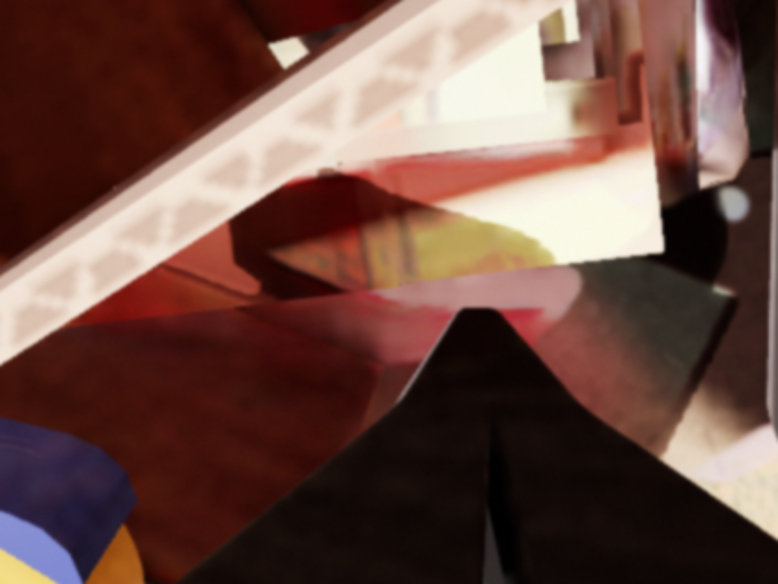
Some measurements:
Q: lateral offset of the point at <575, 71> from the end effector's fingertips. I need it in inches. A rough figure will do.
Best guess: 2 in right.
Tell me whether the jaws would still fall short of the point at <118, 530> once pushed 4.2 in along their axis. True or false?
true
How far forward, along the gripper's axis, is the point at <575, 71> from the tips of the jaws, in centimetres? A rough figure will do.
37 cm or so.
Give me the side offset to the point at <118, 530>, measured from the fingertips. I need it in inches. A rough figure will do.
Close to 6 in left.
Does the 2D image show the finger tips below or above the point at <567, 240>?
The finger tips appear below the point at <567, 240> in the 2D image.
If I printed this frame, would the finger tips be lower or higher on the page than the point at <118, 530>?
The finger tips are higher in the frame.
